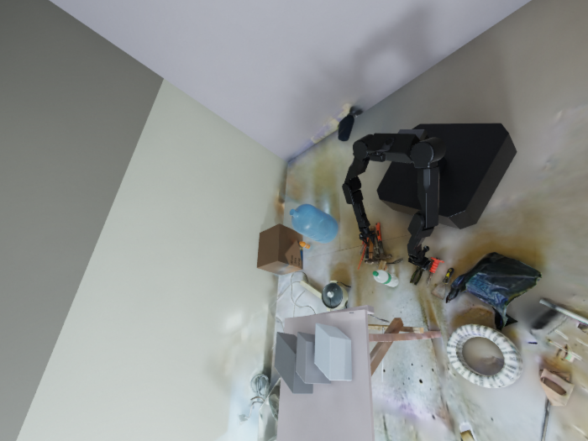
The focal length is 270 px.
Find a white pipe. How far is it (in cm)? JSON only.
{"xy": [574, 315], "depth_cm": 124.0}
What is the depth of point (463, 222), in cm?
161.8
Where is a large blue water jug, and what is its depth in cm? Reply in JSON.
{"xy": [307, 222], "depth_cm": 227.3}
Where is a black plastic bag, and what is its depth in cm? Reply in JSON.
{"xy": [506, 282], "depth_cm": 137.5}
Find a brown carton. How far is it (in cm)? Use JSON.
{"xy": [284, 242], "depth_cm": 259.0}
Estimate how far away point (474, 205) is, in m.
1.550
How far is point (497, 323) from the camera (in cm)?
142.3
